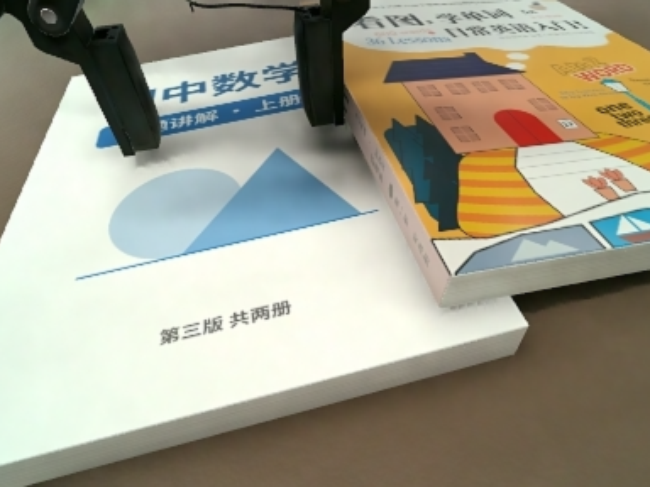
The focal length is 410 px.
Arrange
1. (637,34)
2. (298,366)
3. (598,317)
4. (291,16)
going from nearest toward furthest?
(298,366) < (598,317) < (637,34) < (291,16)

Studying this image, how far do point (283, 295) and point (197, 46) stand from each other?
10.64 inches

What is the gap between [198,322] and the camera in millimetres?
128

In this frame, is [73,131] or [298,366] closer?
[298,366]

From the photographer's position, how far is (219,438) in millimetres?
122

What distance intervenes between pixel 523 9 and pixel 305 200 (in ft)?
0.708

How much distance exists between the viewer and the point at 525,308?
14.0 centimetres

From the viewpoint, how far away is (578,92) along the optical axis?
0.184 m

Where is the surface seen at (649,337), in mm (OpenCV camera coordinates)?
(103, 30, 129)

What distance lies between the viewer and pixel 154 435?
0.113 m

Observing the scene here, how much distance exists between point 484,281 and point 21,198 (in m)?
0.191

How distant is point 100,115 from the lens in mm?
224

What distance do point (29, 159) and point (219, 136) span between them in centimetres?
12.2

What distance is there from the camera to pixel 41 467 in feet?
0.366

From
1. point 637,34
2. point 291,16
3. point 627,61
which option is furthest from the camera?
point 291,16

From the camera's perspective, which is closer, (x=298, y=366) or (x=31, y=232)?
(x=298, y=366)

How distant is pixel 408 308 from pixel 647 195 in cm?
8.8

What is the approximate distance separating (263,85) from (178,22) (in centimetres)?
19.4

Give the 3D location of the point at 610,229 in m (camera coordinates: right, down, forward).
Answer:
(0.085, -0.004, 0.122)

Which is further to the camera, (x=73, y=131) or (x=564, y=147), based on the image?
(x=73, y=131)

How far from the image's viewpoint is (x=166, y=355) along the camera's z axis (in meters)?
0.121

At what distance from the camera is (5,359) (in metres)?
0.126

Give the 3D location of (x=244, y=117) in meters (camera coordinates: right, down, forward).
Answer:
(-0.041, -0.064, 0.208)
